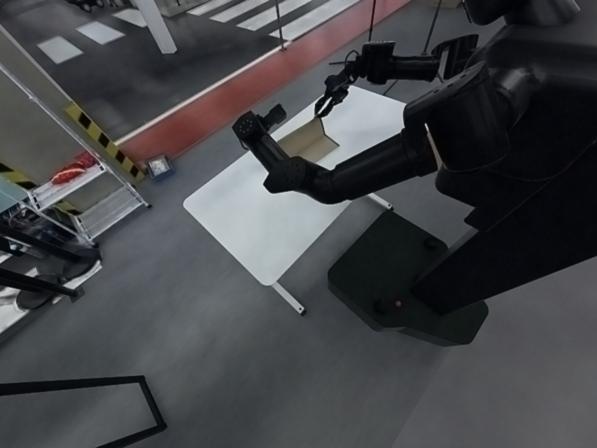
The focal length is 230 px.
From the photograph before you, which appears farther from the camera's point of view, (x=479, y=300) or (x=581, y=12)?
(x=479, y=300)

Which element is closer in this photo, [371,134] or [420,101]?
[420,101]

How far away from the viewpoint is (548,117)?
36.3cm

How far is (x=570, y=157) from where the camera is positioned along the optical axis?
1.275 ft

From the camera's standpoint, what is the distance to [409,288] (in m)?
1.19

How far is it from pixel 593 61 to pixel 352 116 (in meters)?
1.00

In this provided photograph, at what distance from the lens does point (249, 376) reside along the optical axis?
52.22 inches

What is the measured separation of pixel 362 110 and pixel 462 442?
1.72 m

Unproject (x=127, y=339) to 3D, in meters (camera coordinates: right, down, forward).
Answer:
(-1.162, 0.777, 1.500)

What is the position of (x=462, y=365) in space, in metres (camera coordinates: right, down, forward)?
(0.885, 0.761, 1.262)

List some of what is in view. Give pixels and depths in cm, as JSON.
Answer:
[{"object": "rack", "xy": [122, 204], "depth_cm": 205.0}, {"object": "snack bag", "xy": [59, 176], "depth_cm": 167.2}]

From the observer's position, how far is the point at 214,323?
1499 mm

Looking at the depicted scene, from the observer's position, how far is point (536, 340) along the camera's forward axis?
128.8 centimetres

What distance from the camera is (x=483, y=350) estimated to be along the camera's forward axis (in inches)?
50.67

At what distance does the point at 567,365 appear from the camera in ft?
4.00

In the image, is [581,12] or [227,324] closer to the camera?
[581,12]

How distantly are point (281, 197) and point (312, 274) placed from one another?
0.80 meters

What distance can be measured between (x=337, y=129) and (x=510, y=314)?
145.9 centimetres
